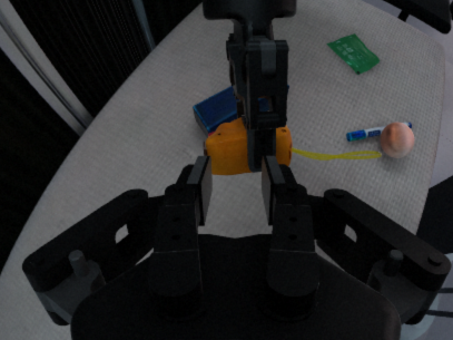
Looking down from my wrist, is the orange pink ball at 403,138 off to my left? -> No
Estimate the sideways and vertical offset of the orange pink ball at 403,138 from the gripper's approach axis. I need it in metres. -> right by 0.263, then down by 0.053
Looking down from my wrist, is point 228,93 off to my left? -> Yes
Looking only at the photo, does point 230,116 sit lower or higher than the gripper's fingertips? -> Higher
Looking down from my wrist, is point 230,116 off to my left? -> Yes
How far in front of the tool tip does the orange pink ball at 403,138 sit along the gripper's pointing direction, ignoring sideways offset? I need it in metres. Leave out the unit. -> 0.245
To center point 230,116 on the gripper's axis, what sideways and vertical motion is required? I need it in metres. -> left by 0.012, then down by 0.031
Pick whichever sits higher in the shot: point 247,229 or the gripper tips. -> The gripper tips
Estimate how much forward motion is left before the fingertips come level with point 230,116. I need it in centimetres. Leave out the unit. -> 28.4
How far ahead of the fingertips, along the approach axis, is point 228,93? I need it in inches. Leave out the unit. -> 12.4
